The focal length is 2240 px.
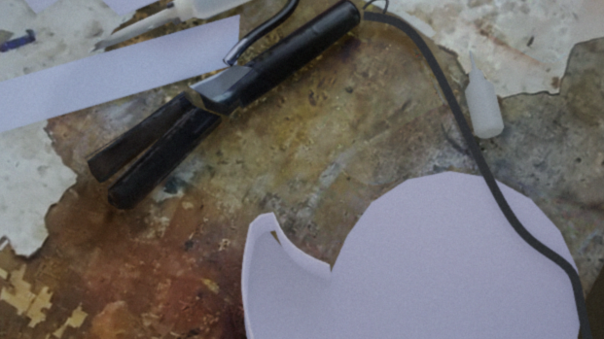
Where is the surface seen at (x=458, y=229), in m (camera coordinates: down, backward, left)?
(0.053, -1.984, -0.138)

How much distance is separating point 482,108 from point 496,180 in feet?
0.214

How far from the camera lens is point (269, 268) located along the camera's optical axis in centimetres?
198.0

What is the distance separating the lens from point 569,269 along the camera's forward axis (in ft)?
6.420

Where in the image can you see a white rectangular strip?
(166,61)

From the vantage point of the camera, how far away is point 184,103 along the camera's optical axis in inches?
78.97

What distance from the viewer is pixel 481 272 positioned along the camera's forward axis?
1970 mm

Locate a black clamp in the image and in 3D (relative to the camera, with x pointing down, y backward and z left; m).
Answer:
[227,84], at (-0.076, -1.999, 0.067)

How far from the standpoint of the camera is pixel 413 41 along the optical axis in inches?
80.32

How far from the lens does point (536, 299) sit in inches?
77.14

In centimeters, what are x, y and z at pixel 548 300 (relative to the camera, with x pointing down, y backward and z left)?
(11.5, -195.9, -21.5)

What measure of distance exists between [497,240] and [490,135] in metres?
0.098

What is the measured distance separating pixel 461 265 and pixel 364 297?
9.0cm

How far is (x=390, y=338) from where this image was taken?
1.954 meters

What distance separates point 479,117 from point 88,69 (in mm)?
361

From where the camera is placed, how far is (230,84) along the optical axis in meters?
1.998
